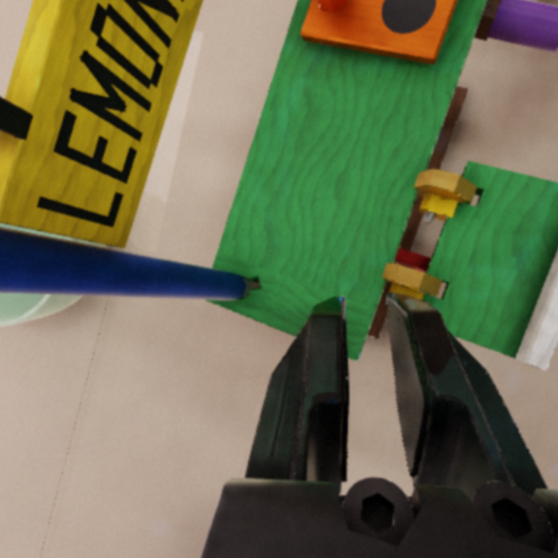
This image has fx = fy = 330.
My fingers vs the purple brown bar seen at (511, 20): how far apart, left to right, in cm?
right 6.2
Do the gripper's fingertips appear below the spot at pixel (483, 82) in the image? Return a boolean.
True
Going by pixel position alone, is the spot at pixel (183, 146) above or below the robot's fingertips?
Above
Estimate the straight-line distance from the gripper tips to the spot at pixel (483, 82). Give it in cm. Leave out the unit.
19.2
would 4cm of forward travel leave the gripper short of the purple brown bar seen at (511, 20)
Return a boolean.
True
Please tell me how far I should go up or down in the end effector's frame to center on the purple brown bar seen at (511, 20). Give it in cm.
up 8.3
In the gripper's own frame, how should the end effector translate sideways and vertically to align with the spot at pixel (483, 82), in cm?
right 7.9, up 6.2
